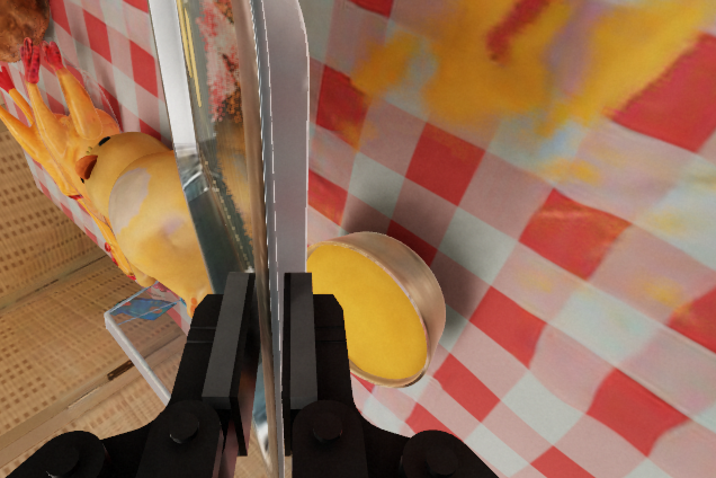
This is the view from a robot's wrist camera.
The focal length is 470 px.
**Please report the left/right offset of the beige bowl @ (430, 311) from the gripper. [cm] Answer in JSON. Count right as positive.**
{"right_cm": 8.5}

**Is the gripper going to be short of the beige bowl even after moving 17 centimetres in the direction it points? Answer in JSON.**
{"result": false}

